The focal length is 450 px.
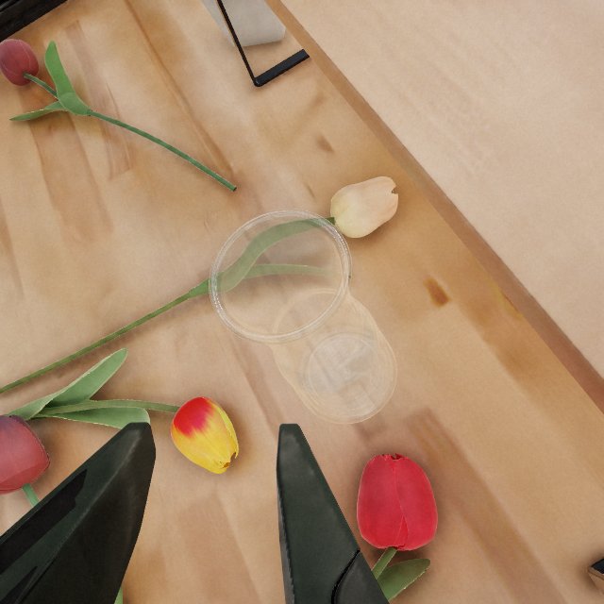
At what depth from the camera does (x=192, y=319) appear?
30.2 centimetres

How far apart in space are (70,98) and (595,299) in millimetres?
435

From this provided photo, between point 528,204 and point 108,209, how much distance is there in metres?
0.327

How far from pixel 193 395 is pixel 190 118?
23.5 centimetres

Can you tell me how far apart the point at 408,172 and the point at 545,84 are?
45mm

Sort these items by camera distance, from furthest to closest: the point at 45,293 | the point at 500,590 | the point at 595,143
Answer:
the point at 45,293
the point at 500,590
the point at 595,143

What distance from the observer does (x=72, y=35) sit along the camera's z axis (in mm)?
464

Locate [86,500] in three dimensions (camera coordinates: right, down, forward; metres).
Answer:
(-0.035, 0.032, 0.073)

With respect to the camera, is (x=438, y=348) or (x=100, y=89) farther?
(x=100, y=89)

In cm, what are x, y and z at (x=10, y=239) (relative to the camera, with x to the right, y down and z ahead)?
(-24.4, -5.3, 37.4)

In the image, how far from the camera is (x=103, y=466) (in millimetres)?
81

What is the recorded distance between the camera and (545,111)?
12.8 cm

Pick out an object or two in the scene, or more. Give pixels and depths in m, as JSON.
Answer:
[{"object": "peach tulip flower", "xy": [347, 212], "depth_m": 0.269}, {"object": "yellow red tulip flower", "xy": [211, 452], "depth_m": 0.239}, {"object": "clear vase", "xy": [278, 290], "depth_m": 0.181}, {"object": "dark red tulip flower", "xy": [14, 63], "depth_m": 0.425}]

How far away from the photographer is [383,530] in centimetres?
20.3

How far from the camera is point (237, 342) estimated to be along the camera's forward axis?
288 millimetres

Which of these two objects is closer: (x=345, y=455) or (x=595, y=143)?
(x=595, y=143)

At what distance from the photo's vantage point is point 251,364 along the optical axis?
0.917 ft

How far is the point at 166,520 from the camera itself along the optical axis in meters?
0.257
